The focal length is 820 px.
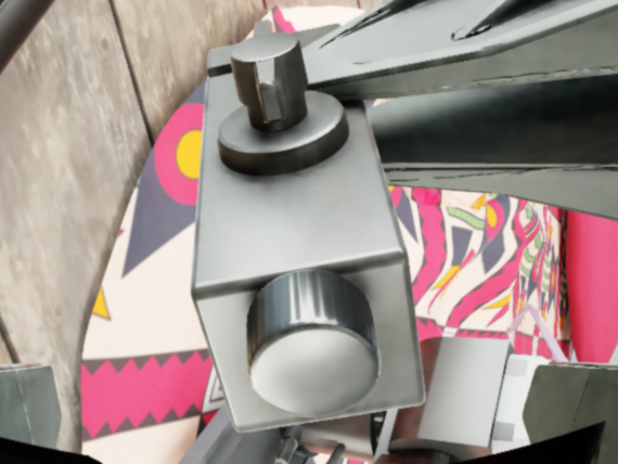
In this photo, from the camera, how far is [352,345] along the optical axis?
4.06 inches

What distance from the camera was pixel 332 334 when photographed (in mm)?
102

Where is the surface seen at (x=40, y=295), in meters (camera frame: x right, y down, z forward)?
(-0.128, 0.030, 0.385)

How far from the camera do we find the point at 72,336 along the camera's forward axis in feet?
1.33

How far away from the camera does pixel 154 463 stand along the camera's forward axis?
0.46 m

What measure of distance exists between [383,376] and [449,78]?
5.3 cm

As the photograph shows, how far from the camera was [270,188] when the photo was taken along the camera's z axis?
0.13 metres

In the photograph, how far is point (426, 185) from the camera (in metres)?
0.16

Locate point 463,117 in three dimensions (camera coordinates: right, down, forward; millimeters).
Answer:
(31, -23, 168)

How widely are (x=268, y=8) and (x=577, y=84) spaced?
0.43 m

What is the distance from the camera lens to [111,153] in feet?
1.41

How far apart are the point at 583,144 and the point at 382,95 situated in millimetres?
38

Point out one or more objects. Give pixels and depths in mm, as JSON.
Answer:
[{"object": "black phone clamp", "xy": [272, 230], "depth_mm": 121}, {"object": "small black wing screw", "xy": [274, 105], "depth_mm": 124}]

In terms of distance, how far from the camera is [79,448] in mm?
413

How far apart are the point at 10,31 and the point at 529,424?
0.810 feet

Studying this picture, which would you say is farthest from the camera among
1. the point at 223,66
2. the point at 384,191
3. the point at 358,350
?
the point at 223,66

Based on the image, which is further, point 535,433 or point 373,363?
point 535,433

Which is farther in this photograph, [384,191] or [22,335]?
[22,335]
